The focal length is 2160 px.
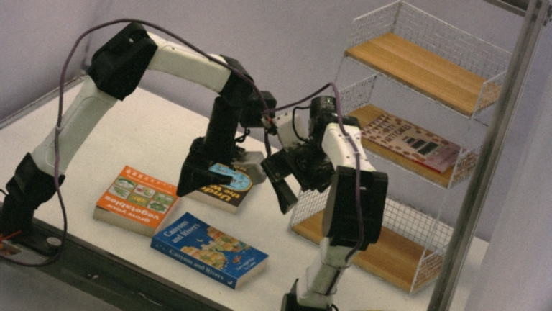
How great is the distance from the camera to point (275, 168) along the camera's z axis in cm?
407.2

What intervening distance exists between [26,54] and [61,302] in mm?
837

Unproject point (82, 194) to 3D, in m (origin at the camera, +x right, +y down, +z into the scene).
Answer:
(-0.391, 0.079, 4.358)

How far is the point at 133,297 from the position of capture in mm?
4048

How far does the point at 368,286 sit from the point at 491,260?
764mm

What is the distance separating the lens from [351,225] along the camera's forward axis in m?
3.728

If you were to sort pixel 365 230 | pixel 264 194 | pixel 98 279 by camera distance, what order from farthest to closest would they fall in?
pixel 264 194 → pixel 98 279 → pixel 365 230

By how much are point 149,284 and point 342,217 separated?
54.2 cm

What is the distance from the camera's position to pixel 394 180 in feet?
15.365

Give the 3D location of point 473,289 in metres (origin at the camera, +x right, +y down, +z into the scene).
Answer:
(0.323, 0.219, 3.531)

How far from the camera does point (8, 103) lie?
4649 mm

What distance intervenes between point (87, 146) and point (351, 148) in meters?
0.903

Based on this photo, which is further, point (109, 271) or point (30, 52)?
point (30, 52)

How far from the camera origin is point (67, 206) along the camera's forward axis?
169.28 inches

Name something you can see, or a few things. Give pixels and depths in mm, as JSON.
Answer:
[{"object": "blue book", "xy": [175, 241], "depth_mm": 4228}]

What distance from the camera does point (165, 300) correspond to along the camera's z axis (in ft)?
13.355

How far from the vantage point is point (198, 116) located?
481.2 cm

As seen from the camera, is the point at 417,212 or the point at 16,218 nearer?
the point at 16,218
